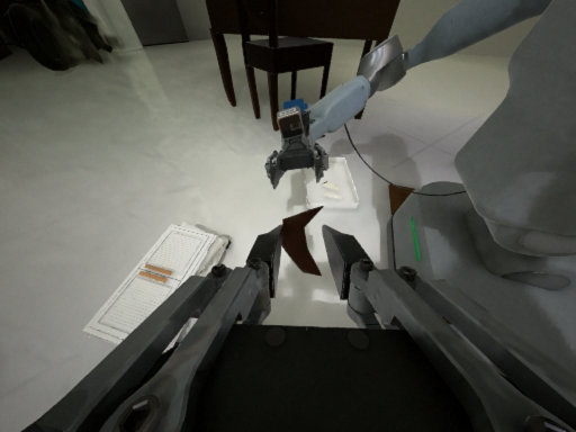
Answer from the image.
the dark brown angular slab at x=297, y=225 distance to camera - 12.6 cm
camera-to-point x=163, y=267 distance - 56.8 cm
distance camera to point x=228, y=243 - 72.2 cm
